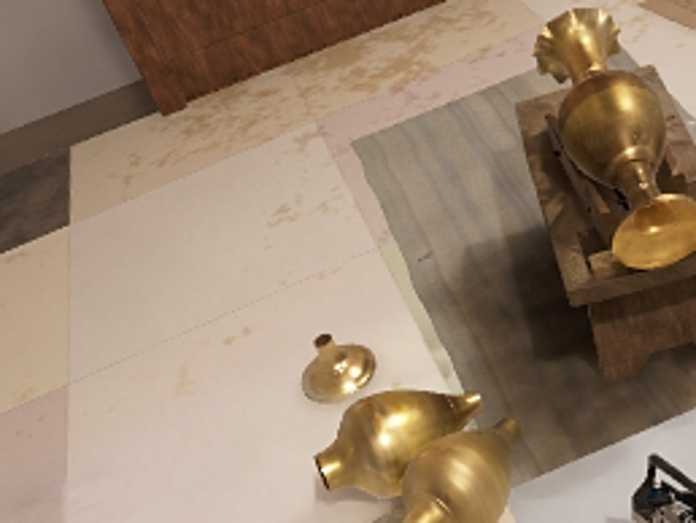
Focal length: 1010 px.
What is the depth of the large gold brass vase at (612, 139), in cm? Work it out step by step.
Physical size ~ 12.7 cm
Opposite edges: (572, 159), (664, 116)
Size in the image = sqrt((664 - 572)**2 + (159 - 116)**2) = 102 px
Distance from the camera = focal length * physical size / size in the image = 1010 * 12.7 / 102 = 125.8 cm
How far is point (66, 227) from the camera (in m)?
2.27
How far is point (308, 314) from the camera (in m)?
1.75
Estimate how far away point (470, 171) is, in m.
1.98
